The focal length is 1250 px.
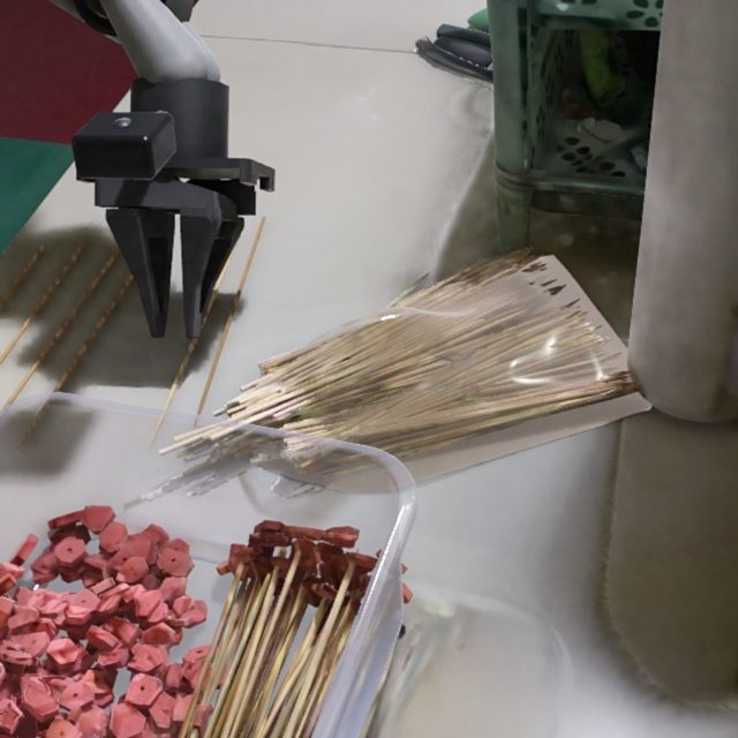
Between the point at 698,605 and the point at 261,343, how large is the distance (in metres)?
0.30

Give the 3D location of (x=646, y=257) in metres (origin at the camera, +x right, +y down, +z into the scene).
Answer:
(0.141, -0.057, 0.638)

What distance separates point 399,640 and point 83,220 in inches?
16.35

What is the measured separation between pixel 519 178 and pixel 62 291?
0.30 metres

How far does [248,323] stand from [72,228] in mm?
172

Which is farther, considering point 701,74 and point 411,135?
point 411,135

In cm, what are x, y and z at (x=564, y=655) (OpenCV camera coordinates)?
(9.1, 13.4, 58.6)

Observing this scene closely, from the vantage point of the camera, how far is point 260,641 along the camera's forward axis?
0.60 meters

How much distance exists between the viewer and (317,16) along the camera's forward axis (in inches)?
41.20

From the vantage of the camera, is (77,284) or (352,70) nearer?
(77,284)

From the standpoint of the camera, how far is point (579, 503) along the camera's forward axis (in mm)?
650

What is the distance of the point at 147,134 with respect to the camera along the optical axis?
620 millimetres

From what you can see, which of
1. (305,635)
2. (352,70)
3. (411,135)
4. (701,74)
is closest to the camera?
(701,74)

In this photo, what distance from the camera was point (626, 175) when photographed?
0.79 metres

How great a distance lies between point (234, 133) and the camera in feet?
3.06

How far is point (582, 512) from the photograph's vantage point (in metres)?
0.65

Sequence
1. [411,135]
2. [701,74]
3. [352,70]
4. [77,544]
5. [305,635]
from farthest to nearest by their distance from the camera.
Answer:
[352,70] > [411,135] > [77,544] > [305,635] > [701,74]

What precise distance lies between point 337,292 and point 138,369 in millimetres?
133

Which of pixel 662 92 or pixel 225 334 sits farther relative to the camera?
pixel 225 334

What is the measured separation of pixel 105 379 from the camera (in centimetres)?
75.2

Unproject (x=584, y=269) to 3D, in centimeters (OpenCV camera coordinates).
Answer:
(13.4, -6.2, 78.3)

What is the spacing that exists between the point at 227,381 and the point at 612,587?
0.855 feet

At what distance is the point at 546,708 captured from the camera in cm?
56.8
